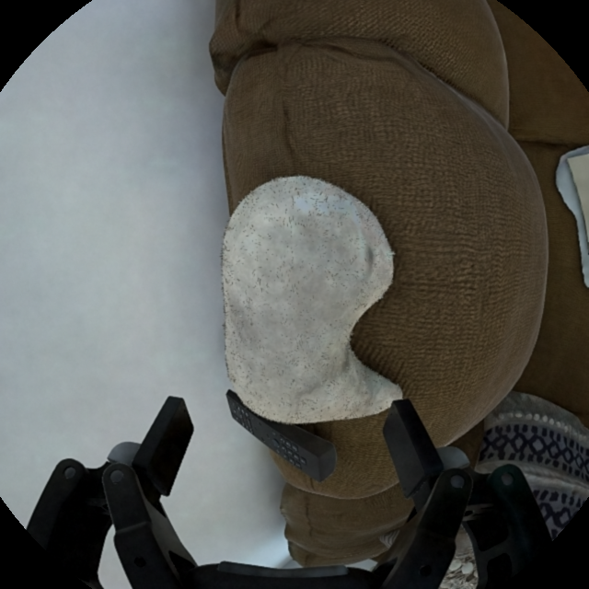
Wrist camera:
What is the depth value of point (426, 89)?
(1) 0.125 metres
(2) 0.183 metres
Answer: (1) 0.125 metres
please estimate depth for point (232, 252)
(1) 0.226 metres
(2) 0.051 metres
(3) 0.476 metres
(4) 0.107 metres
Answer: (4) 0.107 metres
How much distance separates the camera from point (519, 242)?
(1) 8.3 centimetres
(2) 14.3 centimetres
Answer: (2) 14.3 centimetres
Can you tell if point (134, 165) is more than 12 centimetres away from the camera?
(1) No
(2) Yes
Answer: (2) Yes
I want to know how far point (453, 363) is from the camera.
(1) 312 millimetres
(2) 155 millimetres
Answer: (2) 155 millimetres
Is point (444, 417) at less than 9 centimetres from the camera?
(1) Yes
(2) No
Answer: (2) No
